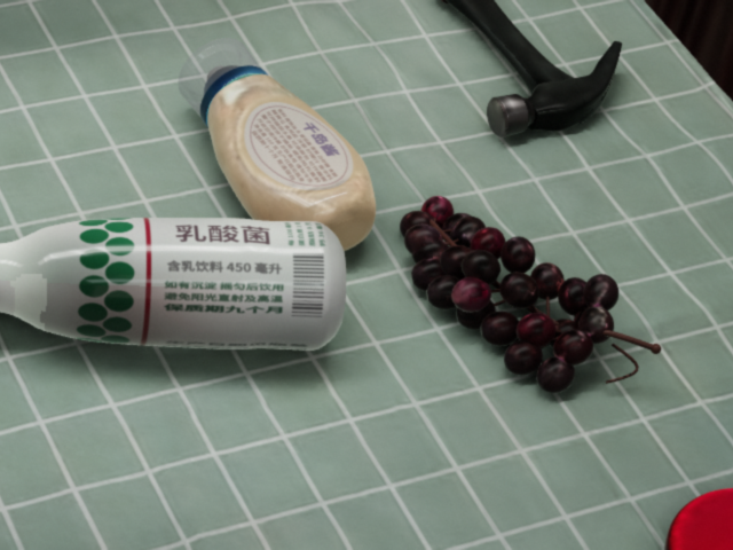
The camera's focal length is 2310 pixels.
[request] what is distance between the point at (351,13) and the beige sauce bottle seen at (275,149)
Measure in m. No need to be exact.
[reply] It comes to 0.2 m.
[request] What's the camera depth reading for the white bottle seen at (252,272)? Measure in m. No need to be exact.
[reply] 1.2 m or so.
[request] Determine whether the point at (351,233) is positioned at a distance of less than 0.72 m from the camera. Answer yes or no.
[reply] no
[request] How far does the camera sit from the dark red grapes seen at (456,252)? Measure in m. No need to be exact.
[reply] Close to 1.3 m.
